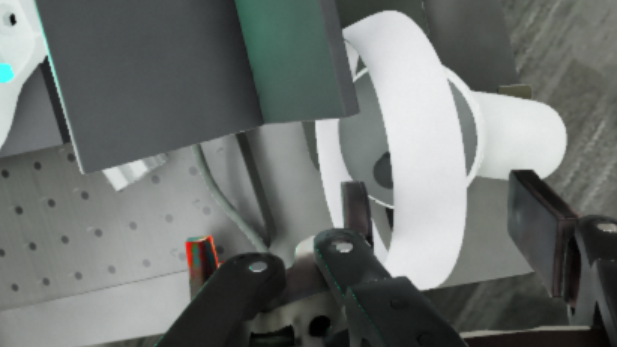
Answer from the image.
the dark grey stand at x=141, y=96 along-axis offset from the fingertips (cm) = 1.7
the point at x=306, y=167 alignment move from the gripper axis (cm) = left: 4.1; down: 4.6
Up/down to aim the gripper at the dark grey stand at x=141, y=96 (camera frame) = up
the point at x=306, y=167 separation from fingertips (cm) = 16.4
